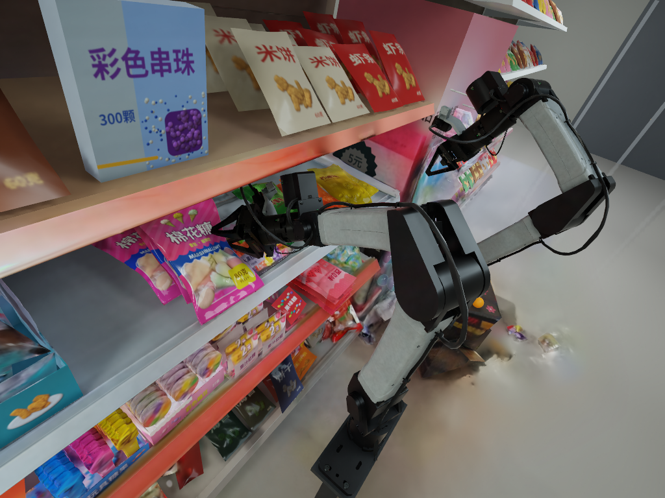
Input: Work out how far the spot at pixel (543, 243) is from the camera's viewpoint. Measure in centimeters. Number only.
Output: 69.5
Input: Work out how far the spot at pixel (7, 331) is from the camera's viewpoint. Measure in centimeters. Number only.
Output: 41.8
Input: Work out how far the spot at pixel (138, 259) is from the camera's viewpoint. Measure in centimeters. Number only.
Output: 60.8
Input: Work out how far the spot at pixel (141, 104) is from the camera's viewpoint. Measure in centimeters. Number only.
Output: 35.1
